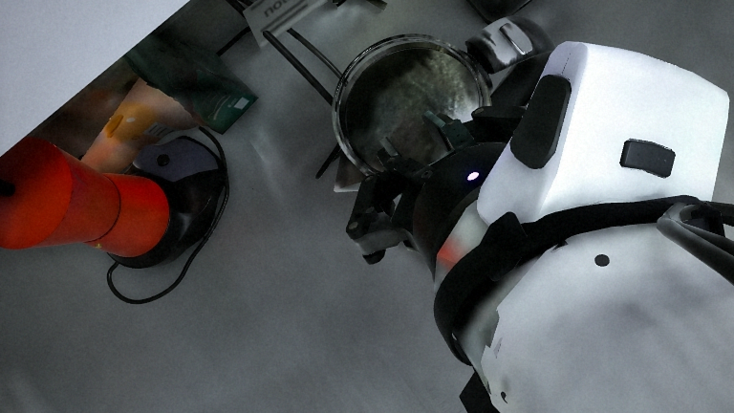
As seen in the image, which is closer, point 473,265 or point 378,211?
point 473,265

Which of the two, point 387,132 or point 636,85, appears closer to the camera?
point 636,85

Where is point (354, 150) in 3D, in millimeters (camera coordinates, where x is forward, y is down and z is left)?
(404, -42, 10)

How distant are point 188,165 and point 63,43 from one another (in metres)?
0.540

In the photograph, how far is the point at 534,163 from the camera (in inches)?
6.77

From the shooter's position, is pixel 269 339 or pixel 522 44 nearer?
pixel 522 44

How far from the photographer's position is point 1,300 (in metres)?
0.718

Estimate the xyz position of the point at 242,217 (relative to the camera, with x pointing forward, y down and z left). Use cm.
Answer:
(67.5, 1.4, 15.8)

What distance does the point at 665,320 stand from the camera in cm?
12.2

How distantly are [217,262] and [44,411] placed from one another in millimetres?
296

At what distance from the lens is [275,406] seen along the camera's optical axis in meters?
0.632

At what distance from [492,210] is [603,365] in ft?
0.226

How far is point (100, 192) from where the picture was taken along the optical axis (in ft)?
1.731

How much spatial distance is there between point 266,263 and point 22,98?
517 mm

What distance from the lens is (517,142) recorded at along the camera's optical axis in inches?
7.25

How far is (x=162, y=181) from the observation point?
658 millimetres

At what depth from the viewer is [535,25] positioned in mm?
435
